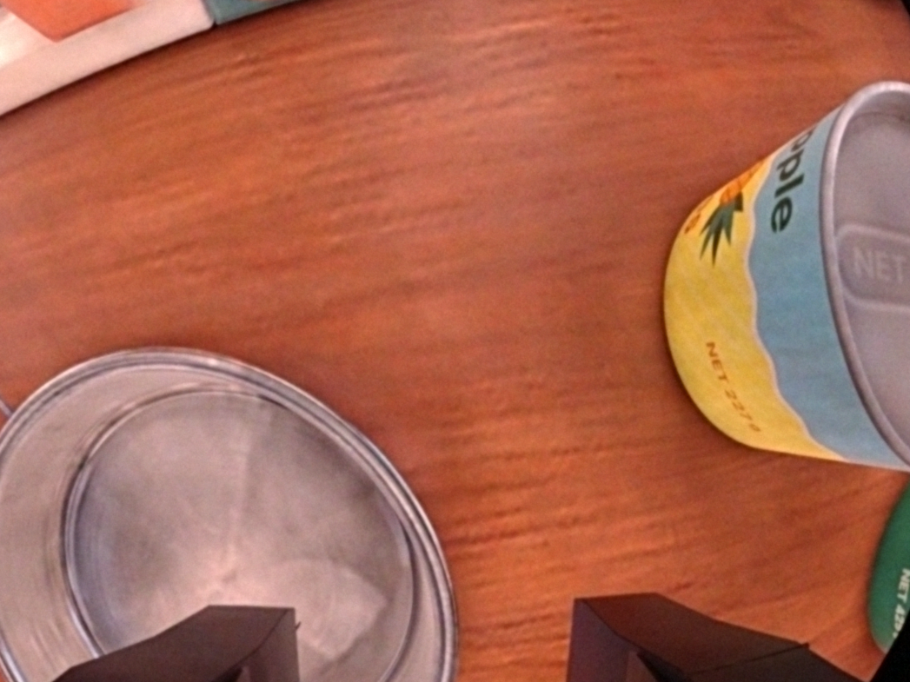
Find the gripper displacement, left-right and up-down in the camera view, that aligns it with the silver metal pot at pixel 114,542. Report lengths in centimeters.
Left by 7.1 centimetres / up by 0.2 centimetres
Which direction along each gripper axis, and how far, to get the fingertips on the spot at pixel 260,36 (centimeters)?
Left by 4.0 centimetres / up by 12.5 centimetres / forward by 4.3 centimetres
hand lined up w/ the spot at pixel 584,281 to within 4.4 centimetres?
No
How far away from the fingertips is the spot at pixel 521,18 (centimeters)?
13.8 centimetres
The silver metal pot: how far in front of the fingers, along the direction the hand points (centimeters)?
4.0 centimetres
